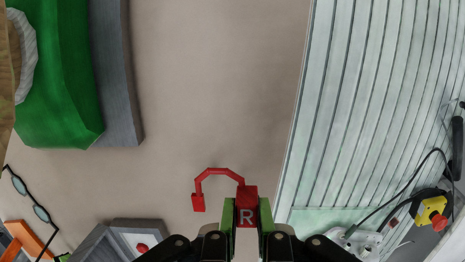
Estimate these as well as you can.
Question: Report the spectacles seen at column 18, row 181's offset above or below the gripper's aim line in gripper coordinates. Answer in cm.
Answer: Shift 2.7 cm down.

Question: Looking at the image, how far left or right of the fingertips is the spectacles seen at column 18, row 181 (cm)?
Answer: 35.4 cm to the left, more or less.

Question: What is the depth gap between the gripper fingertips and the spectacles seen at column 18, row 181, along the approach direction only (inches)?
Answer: Around 2.1 in to go.

